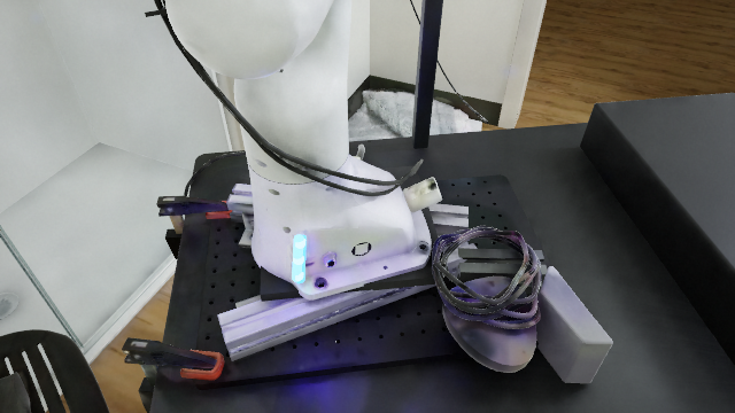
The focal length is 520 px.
(1) I want to know how far the grey oval disc @ (480,344) is from the camera.
Solution: 21.6 inches
(2) Distance of the black office chair @ (63,363) from the lens?
Solution: 34.1 inches
(3) how far apart the black office chair @ (63,363) and the coil @ (447,297)
Solution: 27.1 inches
